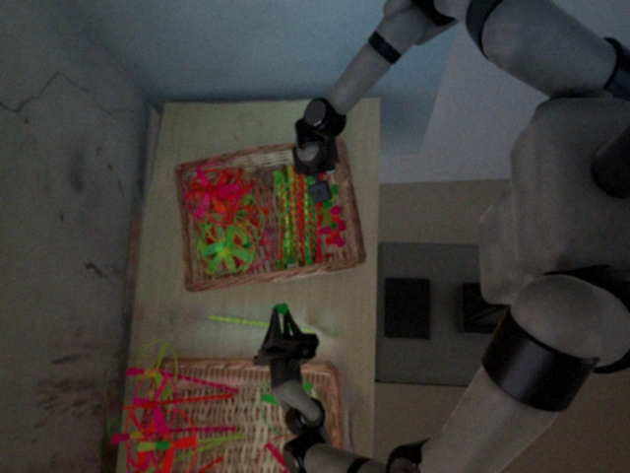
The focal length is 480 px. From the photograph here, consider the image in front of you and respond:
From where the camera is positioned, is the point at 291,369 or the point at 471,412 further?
the point at 291,369

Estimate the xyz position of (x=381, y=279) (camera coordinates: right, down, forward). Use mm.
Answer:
(226, 146, 1643)

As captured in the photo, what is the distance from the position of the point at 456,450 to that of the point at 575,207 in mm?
280

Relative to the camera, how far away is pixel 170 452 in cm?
92.0

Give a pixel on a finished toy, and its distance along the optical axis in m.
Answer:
(146, 446), 0.883 m

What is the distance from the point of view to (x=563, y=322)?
0.409m

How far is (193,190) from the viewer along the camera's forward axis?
1.129 m

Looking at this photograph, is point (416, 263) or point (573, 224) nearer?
point (573, 224)

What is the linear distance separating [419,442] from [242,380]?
57.5 cm

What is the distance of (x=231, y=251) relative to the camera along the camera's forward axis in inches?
41.79

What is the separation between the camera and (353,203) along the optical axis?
1.069 m

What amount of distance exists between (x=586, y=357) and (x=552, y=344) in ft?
0.105

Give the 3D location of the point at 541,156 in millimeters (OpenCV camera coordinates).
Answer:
(251, -89, 533)

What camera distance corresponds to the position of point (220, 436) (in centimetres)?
104.1

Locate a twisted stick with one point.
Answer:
[301, 250]

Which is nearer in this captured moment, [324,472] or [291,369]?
[324,472]

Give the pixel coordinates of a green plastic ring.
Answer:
(241, 252)

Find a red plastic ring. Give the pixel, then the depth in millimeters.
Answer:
(214, 188), 1075 millimeters

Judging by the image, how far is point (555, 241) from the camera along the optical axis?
50.1cm

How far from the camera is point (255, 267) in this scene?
113.7cm

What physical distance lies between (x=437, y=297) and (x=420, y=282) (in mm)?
73
